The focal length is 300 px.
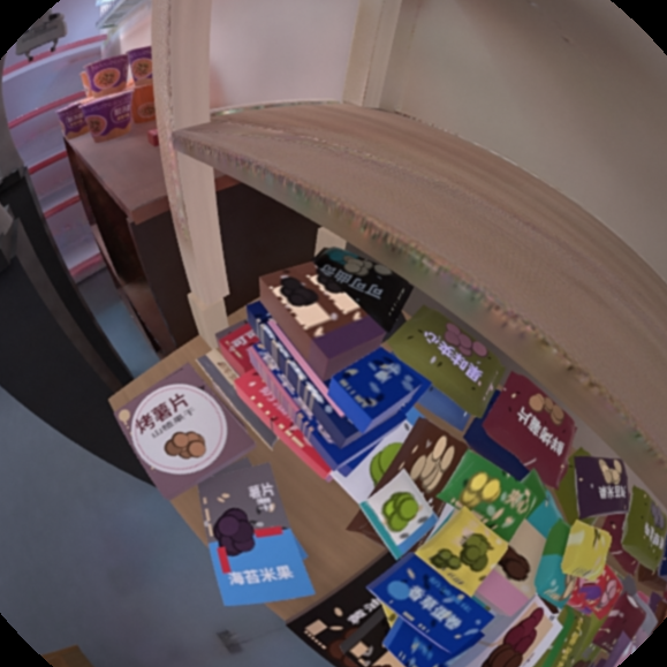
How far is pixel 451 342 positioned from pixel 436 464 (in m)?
0.177

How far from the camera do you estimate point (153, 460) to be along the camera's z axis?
0.863 feet

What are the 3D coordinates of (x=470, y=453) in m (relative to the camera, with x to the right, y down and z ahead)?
(0.122, 0.107, 0.233)

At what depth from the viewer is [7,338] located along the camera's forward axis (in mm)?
219

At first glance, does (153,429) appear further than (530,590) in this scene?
Yes

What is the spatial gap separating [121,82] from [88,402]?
2.562 feet

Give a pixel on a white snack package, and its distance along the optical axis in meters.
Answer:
(500, 631), 0.145 meters

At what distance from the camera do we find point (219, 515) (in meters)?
0.256

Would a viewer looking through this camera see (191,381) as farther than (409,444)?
Yes

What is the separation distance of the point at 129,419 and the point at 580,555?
1.572ft

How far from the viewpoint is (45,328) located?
27.0 cm

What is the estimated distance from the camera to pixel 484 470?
21.9cm

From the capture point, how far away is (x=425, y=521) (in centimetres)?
20.9

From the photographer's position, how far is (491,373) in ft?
1.213

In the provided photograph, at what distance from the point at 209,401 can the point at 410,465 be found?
0.231 metres

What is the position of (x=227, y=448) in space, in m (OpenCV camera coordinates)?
(-0.113, 0.122, 0.289)

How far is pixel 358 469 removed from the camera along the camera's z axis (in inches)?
11.48

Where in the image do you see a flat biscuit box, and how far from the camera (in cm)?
(183, 447), 28.0 cm

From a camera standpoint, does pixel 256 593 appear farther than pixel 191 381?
No

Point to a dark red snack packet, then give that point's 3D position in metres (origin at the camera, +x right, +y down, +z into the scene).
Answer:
(531, 412), at (0.270, 0.108, 0.337)

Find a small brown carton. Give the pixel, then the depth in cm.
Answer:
[343, 341], 20.7 cm
